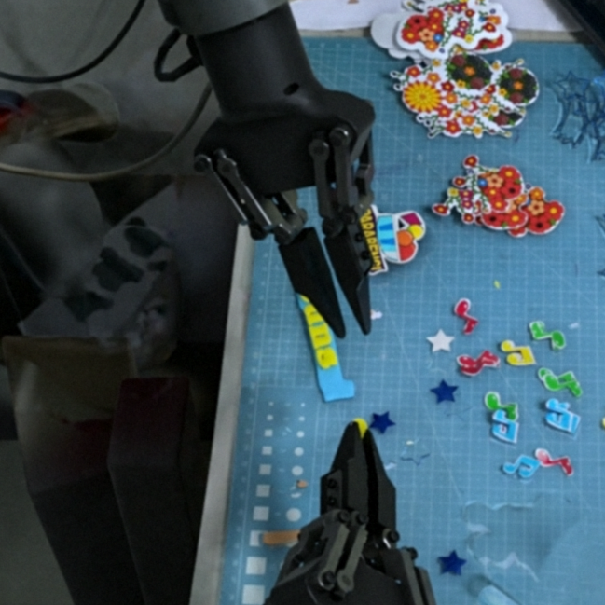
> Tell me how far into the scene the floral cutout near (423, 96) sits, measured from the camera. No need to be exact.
The floral cutout near (423, 96) sits about 47in away.
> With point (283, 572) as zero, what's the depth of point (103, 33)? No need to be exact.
Point (103, 33) is 35in farther back.
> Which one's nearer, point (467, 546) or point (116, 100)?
Point (467, 546) is nearer.
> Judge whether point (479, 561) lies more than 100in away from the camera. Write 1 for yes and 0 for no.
0
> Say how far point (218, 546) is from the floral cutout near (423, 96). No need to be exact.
Estimated: 13in.
